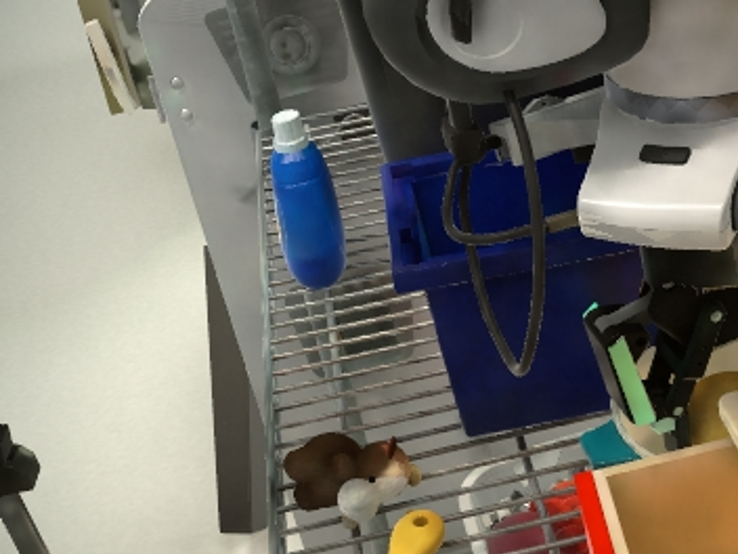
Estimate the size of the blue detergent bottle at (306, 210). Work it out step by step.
Real size ≈ 10.2 cm
Opposite edges: (295, 153), (322, 289)
Size in the image = √((322 - 295)² + (289 - 153)²) = 139 px
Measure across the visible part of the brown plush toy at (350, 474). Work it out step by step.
Real size ≈ 5.4 cm
Opposite edges: (323, 432), (375, 513)
Size in the image = √((375 - 323)² + (513 - 432)²) = 96 px
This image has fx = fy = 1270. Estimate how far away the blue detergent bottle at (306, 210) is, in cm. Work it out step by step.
Depth = focal length · real size / size in the image = 1270 · 10.2 / 139 = 93.2 cm
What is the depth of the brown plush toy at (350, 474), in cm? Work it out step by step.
Depth = focal length · real size / size in the image = 1270 · 5.4 / 96 = 71.4 cm
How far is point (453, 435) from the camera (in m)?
1.44
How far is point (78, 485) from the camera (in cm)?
196.7
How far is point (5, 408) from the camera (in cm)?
217.1
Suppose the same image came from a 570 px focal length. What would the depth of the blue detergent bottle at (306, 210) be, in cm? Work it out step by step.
Depth = focal length · real size / size in the image = 570 · 10.2 / 139 = 41.8 cm
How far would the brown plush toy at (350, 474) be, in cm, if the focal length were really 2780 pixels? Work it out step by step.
Depth = focal length · real size / size in the image = 2780 · 5.4 / 96 = 156.4 cm
